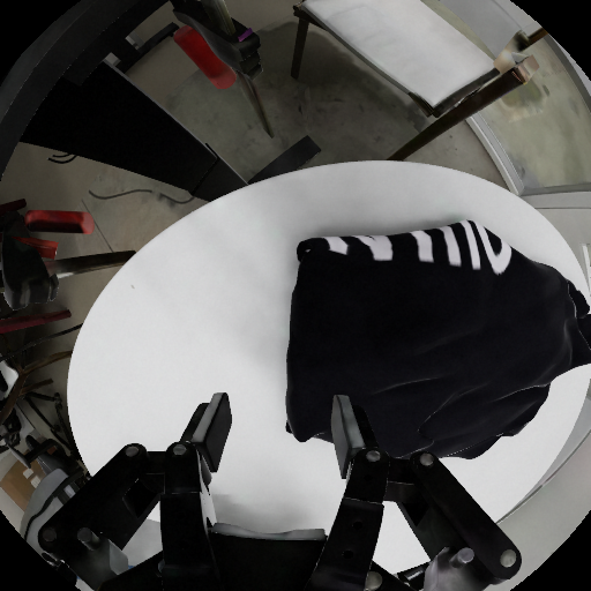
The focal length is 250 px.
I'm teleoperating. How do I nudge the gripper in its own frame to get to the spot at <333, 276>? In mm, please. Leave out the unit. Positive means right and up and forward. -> [28, 61, 29]
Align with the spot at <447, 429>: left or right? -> right
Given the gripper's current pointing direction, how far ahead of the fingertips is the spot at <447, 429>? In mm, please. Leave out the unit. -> 30
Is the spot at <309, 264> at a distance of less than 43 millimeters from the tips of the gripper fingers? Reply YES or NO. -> NO
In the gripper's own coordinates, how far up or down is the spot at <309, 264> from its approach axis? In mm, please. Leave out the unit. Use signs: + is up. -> 67
